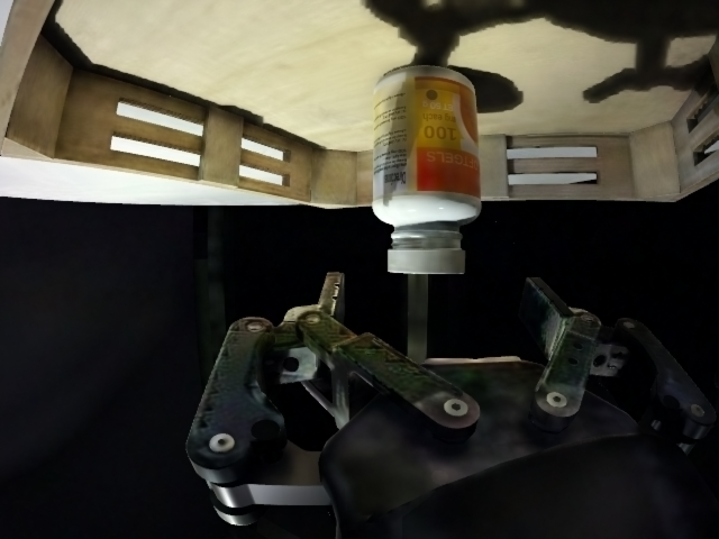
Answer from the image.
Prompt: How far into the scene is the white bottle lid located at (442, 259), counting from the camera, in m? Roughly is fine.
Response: The depth is 0.16 m.

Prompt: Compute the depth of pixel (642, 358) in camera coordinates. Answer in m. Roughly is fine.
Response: Somewhere near 0.09 m.

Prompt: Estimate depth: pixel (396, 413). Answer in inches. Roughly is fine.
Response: Around 3 in.

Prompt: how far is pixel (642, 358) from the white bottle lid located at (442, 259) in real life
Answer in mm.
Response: 97 mm or so.

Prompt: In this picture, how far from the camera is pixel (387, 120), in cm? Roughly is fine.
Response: Approximately 16 cm.

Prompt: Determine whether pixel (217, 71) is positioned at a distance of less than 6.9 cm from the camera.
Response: Nope.

